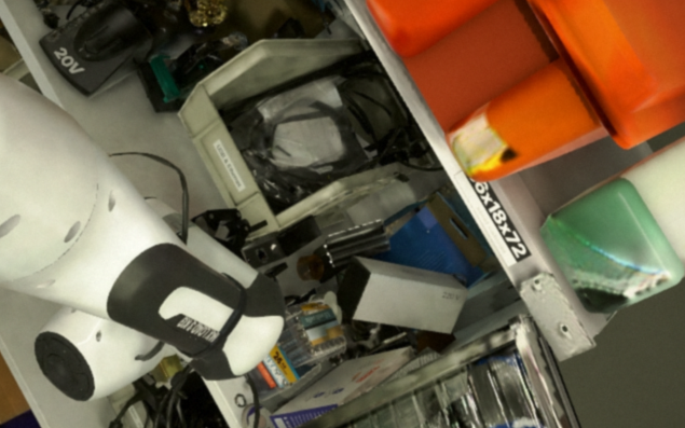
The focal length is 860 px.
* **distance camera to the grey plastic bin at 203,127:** 106 centimetres
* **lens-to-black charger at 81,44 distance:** 103 centimetres
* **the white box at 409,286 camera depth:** 105 centimetres
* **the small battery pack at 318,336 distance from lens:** 97 centimetres
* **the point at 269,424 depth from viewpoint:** 97 centimetres
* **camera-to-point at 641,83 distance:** 56 centimetres
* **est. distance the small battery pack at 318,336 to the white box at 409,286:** 14 centimetres
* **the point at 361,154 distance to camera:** 115 centimetres
